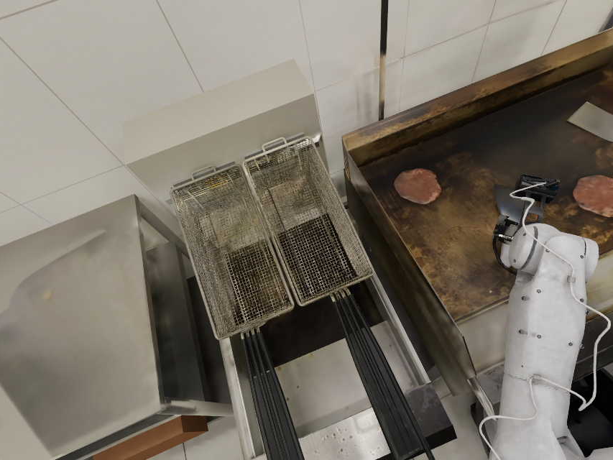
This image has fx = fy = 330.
the wire fryer basket seen at (412,440)–the white handled metal spatula seen at (596,126) distance = 1011 millimetres
the white handled metal spatula seen at (596,126) depth from viewpoint = 912 millimetres
measured distance the smaller pink raw burger patty seen at (422,185) to the surface at (381,237) = 181 millimetres
the wire fryer basket seen at (412,440) depth estimate = 457 millimetres
the smaller pink raw burger patty seen at (422,185) vs the surface at (291,116) nearer = the surface at (291,116)
spatial distance the surface at (118,386) to the surface at (494,86) = 1266 millimetres
depth reading for the surface at (118,386) = 810 millimetres
